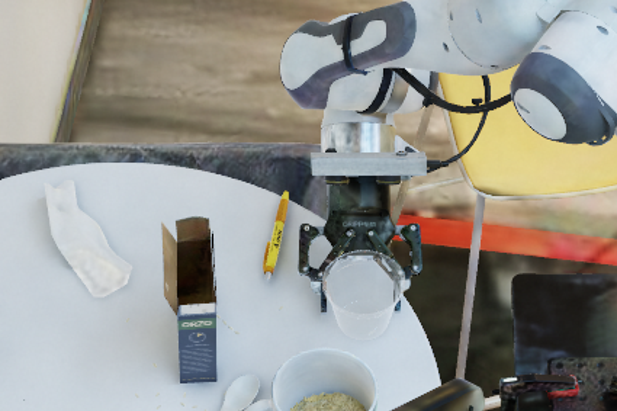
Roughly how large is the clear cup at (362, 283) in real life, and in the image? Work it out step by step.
Actual size ≈ 9.8 cm
Edge pixels: (341, 328), (378, 252)
Size in the image = √((378 − 341)² + (328 − 252)²) = 85 px
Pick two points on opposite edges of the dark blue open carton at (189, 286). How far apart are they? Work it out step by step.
Actual size ≈ 19.5 cm
Edge pixels: (186, 217), (194, 383)
Size in the image = √((194 − 186)² + (383 − 217)²) = 166 px
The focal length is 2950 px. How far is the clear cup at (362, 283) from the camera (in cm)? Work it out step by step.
Distance from the camera = focal length × actual size ÷ size in the image = 2950 × 9.8 ÷ 85 = 340.1 cm
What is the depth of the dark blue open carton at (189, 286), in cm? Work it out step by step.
Distance from the camera = focal length × actual size ÷ size in the image = 2950 × 19.5 ÷ 166 = 346.5 cm
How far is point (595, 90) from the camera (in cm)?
302.4
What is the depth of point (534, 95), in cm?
302.2
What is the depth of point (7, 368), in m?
3.40
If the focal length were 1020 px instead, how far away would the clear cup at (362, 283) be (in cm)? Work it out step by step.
Distance from the camera = focal length × actual size ÷ size in the image = 1020 × 9.8 ÷ 85 = 117.6 cm
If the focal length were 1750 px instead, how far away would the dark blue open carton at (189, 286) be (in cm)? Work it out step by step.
Distance from the camera = focal length × actual size ÷ size in the image = 1750 × 19.5 ÷ 166 = 205.6 cm
